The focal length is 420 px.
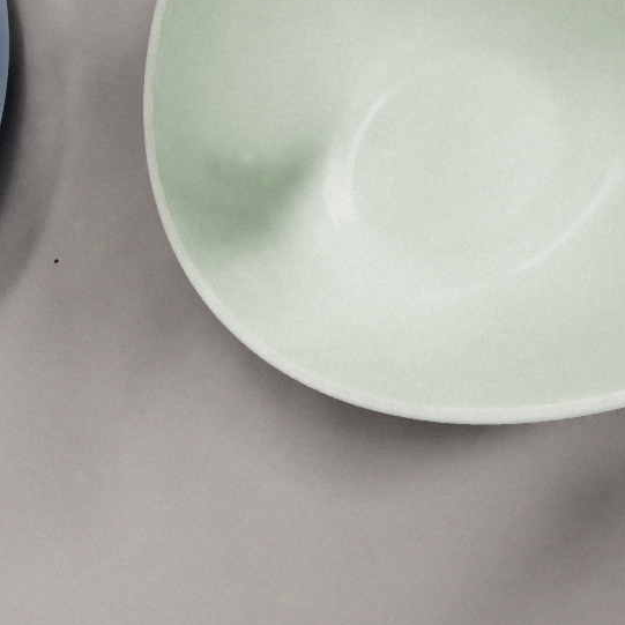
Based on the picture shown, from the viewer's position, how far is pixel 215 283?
0.098m

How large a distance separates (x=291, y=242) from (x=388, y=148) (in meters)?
0.039

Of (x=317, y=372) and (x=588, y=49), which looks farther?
(x=588, y=49)

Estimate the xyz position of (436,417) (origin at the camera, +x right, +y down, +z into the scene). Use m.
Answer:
(0.021, 0.021, 0.080)

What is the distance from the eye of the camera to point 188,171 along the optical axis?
0.364 feet

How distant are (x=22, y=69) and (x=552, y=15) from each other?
197 mm

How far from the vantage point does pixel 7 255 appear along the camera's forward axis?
182 mm

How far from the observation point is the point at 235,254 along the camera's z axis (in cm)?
11.5

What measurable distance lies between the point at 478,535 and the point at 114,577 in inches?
5.71

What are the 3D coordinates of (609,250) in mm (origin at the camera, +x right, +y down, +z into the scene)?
(66, -11, 118)

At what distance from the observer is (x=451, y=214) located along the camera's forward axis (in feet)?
0.445

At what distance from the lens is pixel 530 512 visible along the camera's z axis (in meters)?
0.125

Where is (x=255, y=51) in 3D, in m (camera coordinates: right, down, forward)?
(-0.019, -0.067, 0.128)

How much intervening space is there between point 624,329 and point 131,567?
180mm

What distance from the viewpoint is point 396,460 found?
0.442ft

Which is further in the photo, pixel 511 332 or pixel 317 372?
pixel 511 332

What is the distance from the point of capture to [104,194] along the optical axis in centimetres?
17.1

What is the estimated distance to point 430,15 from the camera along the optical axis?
139 mm

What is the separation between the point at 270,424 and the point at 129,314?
0.074 meters

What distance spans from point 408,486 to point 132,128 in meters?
0.167
